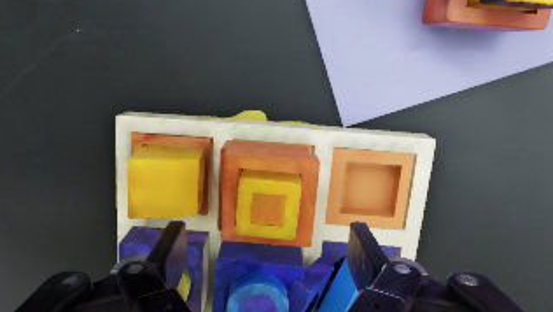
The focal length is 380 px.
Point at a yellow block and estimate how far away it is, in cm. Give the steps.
Location: (174, 184)
Edges: (127, 181), (203, 181)
Size in pixels = 203 − 127 = 76 px
Physical size ≈ 4.5 cm
Depth = focal length × physical size ÷ size in pixels = 380 × 4.5 ÷ 76 = 22.5 cm
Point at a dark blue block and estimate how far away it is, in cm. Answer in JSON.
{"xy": [296, 297], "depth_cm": 23.3}
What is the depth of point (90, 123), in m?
0.272
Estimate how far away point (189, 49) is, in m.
0.258
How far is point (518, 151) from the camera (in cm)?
26.7
